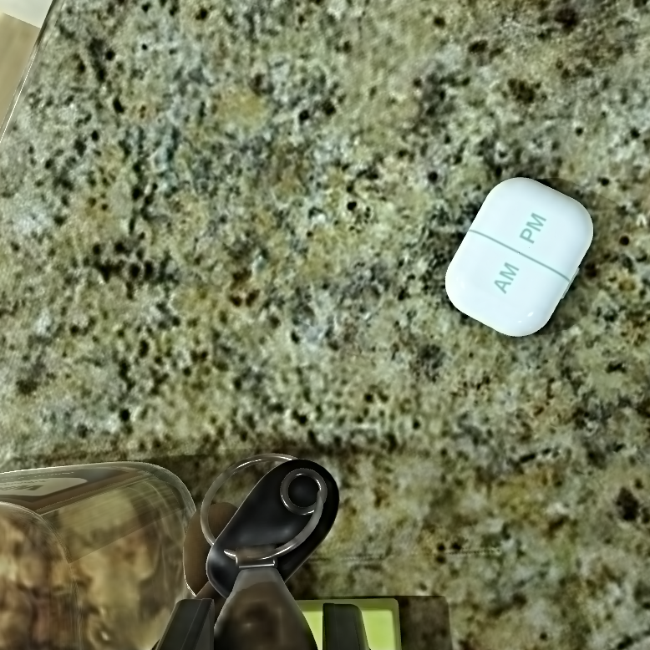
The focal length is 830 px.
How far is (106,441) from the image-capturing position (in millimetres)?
377

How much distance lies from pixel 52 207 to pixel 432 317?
0.607 feet

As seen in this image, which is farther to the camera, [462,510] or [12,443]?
[12,443]

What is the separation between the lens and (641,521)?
334 mm

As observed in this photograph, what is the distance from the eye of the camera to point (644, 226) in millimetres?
339

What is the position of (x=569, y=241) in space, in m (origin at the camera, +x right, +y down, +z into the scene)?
(0.094, -0.033, 0.323)

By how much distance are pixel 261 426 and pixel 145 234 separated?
10.2cm

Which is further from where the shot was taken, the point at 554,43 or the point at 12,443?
the point at 12,443

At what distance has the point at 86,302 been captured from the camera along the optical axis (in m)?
0.382

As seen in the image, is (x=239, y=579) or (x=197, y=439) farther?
(x=197, y=439)

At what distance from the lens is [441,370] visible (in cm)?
35.1

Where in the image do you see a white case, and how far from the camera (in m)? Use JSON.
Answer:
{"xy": [539, 246], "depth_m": 0.325}

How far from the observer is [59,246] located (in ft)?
1.266

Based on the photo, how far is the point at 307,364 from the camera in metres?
0.362

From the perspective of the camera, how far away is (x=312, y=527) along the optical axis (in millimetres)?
173

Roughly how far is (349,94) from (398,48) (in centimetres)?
2.9

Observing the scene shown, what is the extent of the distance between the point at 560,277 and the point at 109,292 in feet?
0.651

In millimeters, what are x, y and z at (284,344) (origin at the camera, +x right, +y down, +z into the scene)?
(-18, 9, 364)
